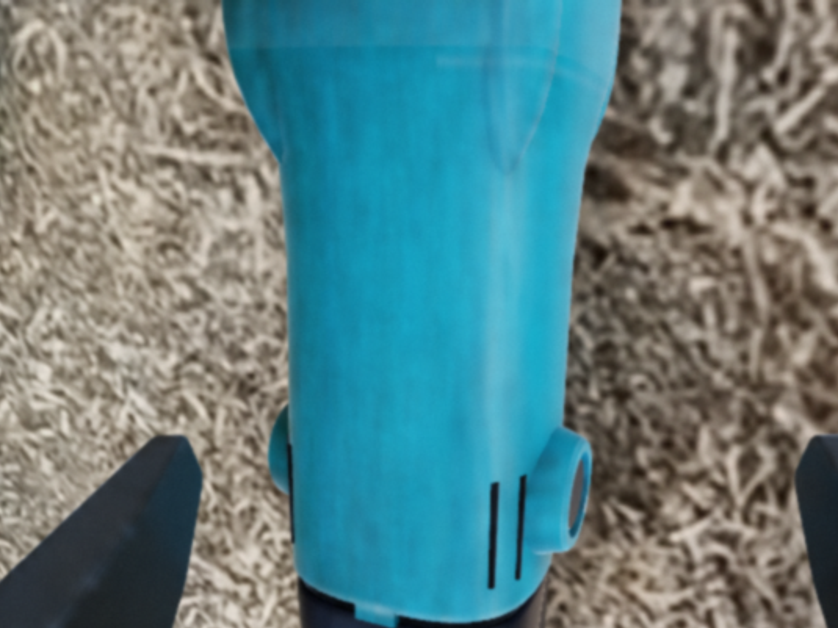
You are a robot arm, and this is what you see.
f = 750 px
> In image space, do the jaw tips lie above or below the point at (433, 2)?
The jaw tips appear below the point at (433, 2) in the picture.
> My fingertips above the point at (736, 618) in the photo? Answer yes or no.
Yes.
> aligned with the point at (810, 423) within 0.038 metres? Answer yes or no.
no
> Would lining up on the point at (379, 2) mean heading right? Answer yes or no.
no
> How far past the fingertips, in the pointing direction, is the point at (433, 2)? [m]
Looks like 0.050 metres.
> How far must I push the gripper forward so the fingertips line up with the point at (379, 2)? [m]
Still 0.053 metres.
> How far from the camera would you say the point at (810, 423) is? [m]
Around 0.174 metres.
